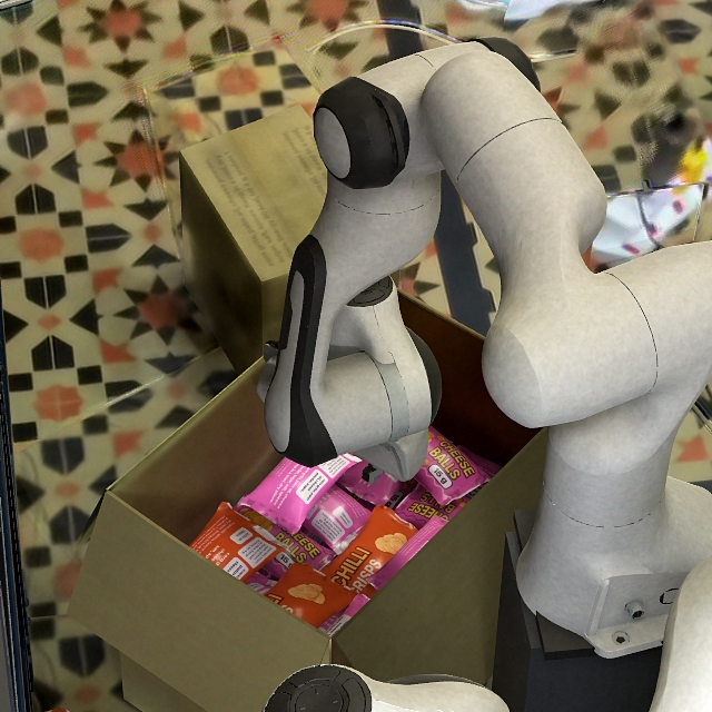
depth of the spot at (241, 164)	3.53 meters
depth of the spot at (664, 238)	3.77 meters
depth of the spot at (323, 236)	2.76 meters
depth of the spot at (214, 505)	3.22 meters
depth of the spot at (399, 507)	3.24 meters
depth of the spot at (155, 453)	3.04 meters
